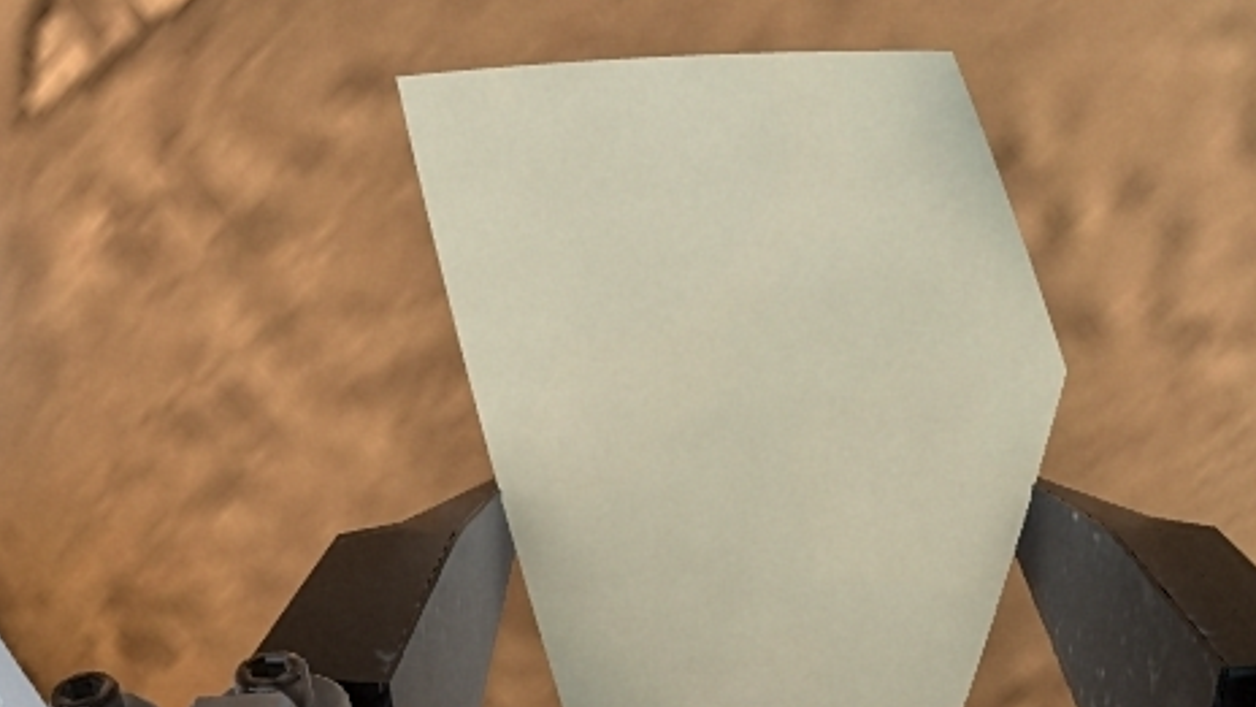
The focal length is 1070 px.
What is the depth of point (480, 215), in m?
0.116
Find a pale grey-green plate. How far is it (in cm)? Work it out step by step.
Position in the image: (772, 488)
Edges: (509, 529), (1060, 391)
Span in the image = sqrt((1060 - 509)**2 + (529 - 391)**2) = 568 px
Real span ~ 6.5 cm
Distance = focal length * real span / span in the image = 1070 * 6.5 / 568 = 12.2 cm
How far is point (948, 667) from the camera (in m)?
0.124
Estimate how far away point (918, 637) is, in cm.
12.3
